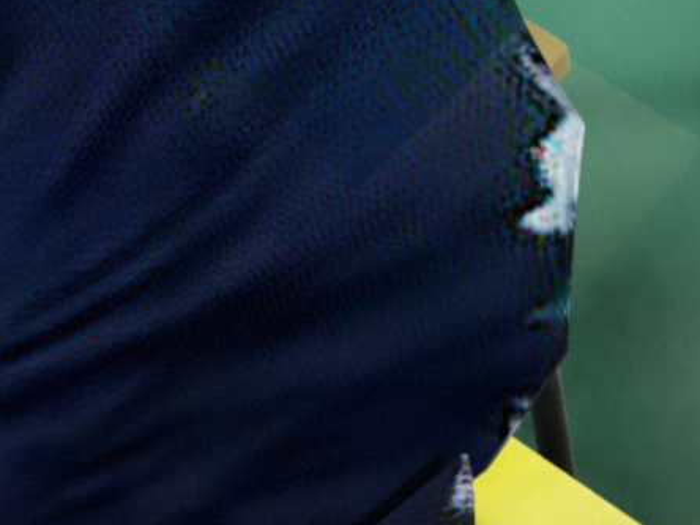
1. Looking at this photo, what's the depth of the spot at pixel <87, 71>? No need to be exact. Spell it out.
one hundred sixty-nine centimetres
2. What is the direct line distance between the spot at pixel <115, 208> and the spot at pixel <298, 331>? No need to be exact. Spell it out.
eleven centimetres
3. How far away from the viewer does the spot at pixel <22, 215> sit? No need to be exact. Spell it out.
one hundred sixty-six centimetres
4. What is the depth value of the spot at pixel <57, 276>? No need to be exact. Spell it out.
one hundred sixty-six centimetres
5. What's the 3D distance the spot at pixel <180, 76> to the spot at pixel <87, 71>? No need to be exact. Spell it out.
five centimetres
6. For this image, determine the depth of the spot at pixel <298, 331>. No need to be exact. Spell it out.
one hundred sixty-nine centimetres
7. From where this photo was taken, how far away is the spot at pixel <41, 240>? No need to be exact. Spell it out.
one hundred sixty-six centimetres
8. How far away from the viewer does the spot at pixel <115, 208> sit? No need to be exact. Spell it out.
one hundred sixty-seven centimetres
